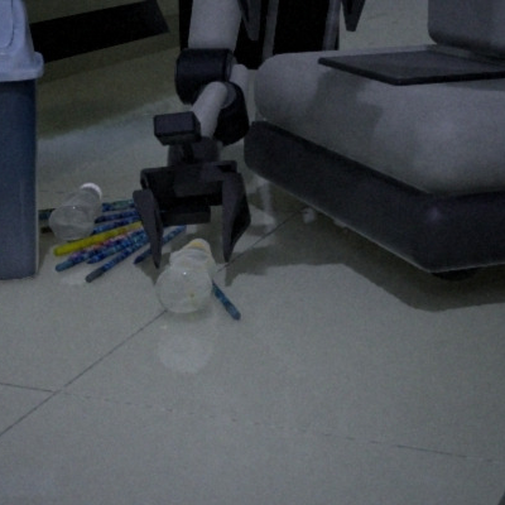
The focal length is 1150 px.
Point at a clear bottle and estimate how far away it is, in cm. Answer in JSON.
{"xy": [183, 272], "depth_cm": 106.2}
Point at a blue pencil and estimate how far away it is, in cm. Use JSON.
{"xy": [142, 244], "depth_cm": 131.1}
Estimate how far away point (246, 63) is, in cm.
273.2
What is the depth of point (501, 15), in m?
1.185
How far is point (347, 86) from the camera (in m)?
1.201
